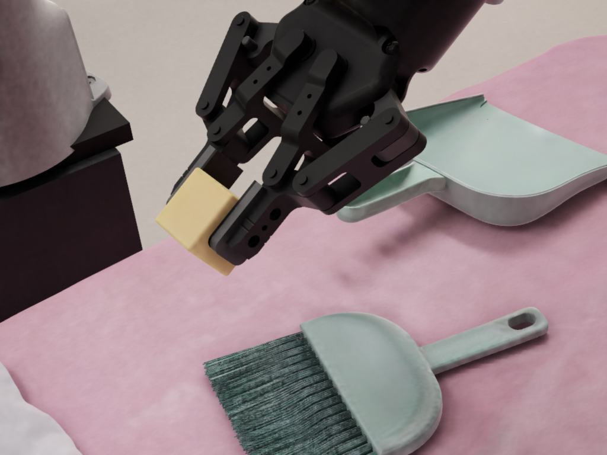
Operator: Tell me which of the green brush at (297, 406) and the yellow block at (207, 206) is more distant from the lens. Reply in plain English.
Robot: That would be the green brush.
Operator: Camera-to-pixel (507, 177) range? (Unit: m) A rough figure will do. Reply in plain English.
Robot: 0.92 m.
Operator: Estimate the camera's range to pixel (415, 390). (Unit: m) A rough figure will do. Reply in plain English.
Robot: Around 0.76 m.
Operator: Determine whether pixel (255, 82) is positioned farther from the camera than pixel (426, 346).
Robot: no
Operator: Is pixel (369, 451) at a shallower depth than pixel (17, 91)?
Robot: yes
Operator: Could you estimate how far pixel (559, 165) is from the camera? (Unit: m) A rough figure will do. Reply in plain English.
Robot: That's 0.93 m.
